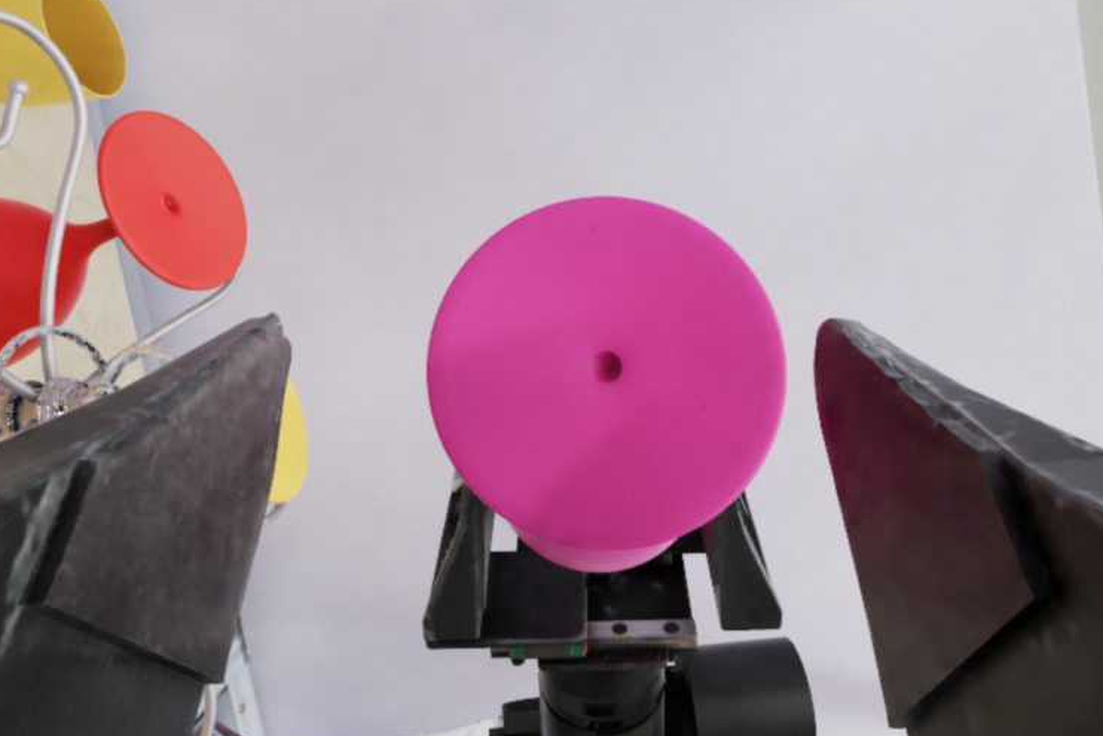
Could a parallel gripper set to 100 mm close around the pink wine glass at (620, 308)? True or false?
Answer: true
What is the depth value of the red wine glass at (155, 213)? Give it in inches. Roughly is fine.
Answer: 14 in
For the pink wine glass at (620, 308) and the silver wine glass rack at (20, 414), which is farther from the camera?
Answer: the silver wine glass rack
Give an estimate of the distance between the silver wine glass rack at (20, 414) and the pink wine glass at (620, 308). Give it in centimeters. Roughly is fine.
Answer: 21 cm
